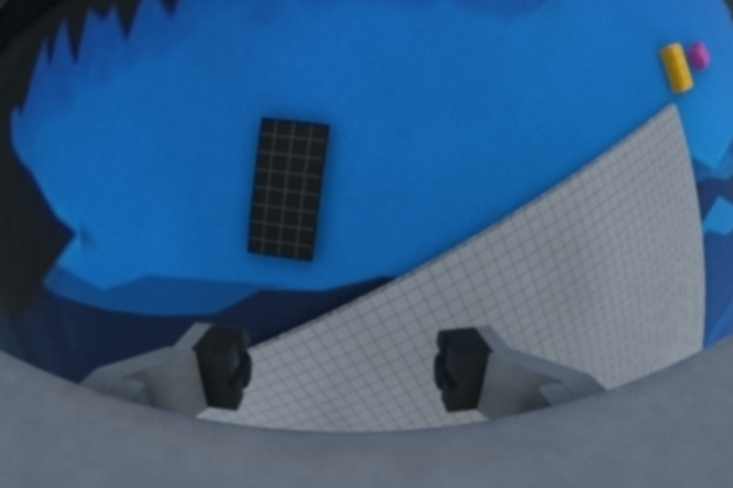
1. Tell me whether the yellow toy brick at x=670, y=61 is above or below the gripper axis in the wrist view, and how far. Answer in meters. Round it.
0.13 m up.
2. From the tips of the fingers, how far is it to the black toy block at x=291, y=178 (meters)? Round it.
0.08 m.
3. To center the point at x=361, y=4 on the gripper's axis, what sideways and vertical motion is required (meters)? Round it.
0.01 m to the right, then 0.13 m up.
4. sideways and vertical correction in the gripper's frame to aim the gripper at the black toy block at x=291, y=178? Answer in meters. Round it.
0.02 m to the left, then 0.05 m up.
